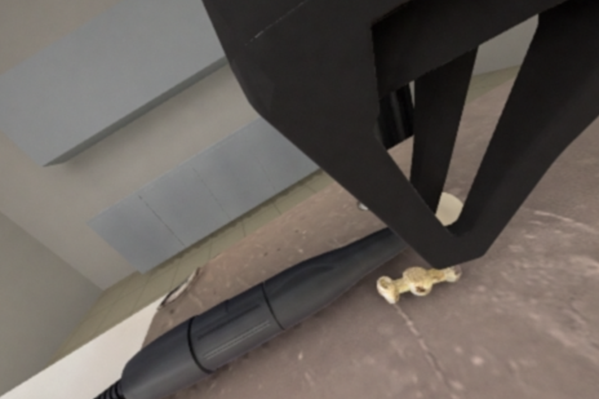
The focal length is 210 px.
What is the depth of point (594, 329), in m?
0.060
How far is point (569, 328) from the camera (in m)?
0.063
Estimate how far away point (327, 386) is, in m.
0.080
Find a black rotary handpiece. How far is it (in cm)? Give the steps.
Pixel: (304, 284)
Endpoints: (231, 298), (259, 345)
Size in pixels = sqrt((259 - 231)**2 + (345 - 298)**2) = 55 px
Physical size ~ 2.5 cm
Distance from the camera = focal length * physical size / size in pixels = 210 * 2.5 / 55 = 9.5 cm
